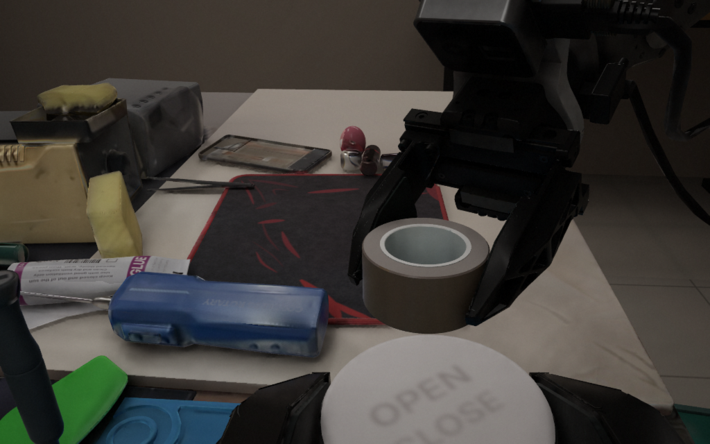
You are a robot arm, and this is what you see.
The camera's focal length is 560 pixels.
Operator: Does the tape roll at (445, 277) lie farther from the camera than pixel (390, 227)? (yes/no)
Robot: No
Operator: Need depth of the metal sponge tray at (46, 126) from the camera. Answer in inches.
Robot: 17.2 inches
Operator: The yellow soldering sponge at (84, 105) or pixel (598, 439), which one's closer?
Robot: Pixel (598, 439)
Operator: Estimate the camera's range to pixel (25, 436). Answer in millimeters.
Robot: 287 millimeters
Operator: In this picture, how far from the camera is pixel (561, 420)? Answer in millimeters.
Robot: 79 millimeters
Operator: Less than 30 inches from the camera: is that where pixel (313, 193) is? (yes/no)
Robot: Yes
